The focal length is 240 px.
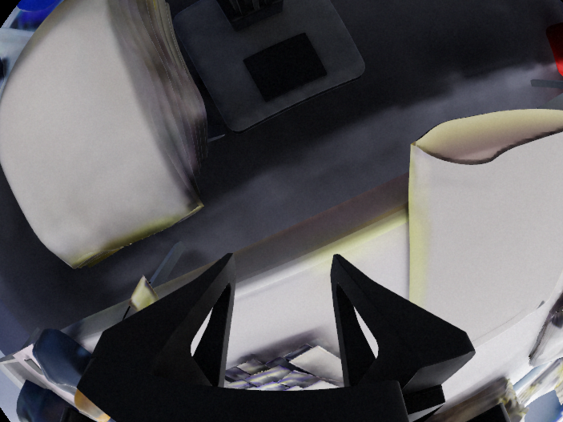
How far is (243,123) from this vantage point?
2.195ft

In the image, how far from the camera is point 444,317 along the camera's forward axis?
0.224m

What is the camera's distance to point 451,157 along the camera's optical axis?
158mm

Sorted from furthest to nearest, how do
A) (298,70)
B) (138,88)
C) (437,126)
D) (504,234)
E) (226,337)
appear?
(298,70)
(138,88)
(504,234)
(437,126)
(226,337)

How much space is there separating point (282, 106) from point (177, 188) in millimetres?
493

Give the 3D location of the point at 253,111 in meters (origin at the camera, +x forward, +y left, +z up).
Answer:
(0.650, 0.083, 0.288)

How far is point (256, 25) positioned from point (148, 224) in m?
0.621

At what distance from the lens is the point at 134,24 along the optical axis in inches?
8.92

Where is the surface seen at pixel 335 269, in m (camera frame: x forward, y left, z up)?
(0.106, -0.025, -0.027)

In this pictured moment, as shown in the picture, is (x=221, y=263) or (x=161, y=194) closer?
(x=221, y=263)

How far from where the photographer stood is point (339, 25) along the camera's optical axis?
54.8 cm

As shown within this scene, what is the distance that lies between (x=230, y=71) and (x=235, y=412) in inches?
28.87

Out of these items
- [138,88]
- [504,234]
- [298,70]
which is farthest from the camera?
[298,70]

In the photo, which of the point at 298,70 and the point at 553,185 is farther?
the point at 298,70

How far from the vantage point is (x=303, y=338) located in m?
0.231

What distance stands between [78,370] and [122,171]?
13.42 inches

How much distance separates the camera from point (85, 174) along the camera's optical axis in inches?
10.08

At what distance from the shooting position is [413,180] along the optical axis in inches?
6.44

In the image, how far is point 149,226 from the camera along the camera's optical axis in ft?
0.991

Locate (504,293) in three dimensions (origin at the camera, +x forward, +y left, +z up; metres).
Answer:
(0.220, -0.318, -0.116)

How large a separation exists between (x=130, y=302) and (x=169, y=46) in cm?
41.1

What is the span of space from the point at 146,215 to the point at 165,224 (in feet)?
0.102

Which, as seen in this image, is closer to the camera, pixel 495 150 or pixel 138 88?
pixel 495 150
